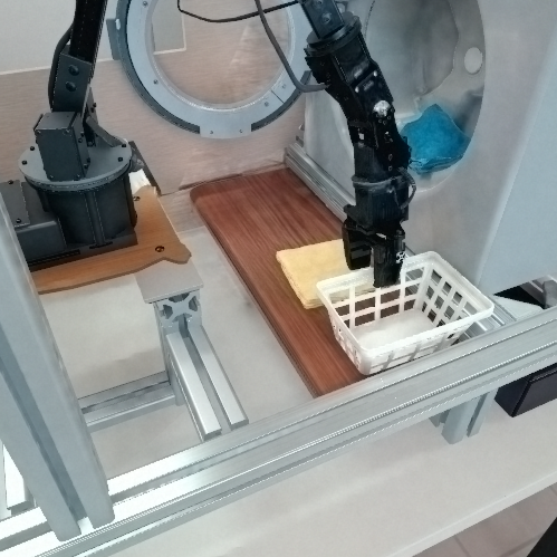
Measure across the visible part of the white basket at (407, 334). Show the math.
Actual span ≈ 14.8 cm
Edges: (333, 331), (471, 283)
Span in the image = sqrt((471 - 333)^2 + (331 - 283)^2) = 146 px
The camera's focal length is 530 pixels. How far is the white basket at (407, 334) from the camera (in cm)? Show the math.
Distance = focal length * actual span / span in the image = 530 * 14.8 / 146 = 53.7 cm
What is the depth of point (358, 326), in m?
0.574
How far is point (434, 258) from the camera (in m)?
0.577
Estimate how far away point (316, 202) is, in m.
0.769
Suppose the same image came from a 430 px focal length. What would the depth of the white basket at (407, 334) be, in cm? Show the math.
Distance = focal length * actual span / span in the image = 430 * 14.8 / 146 = 43.6 cm
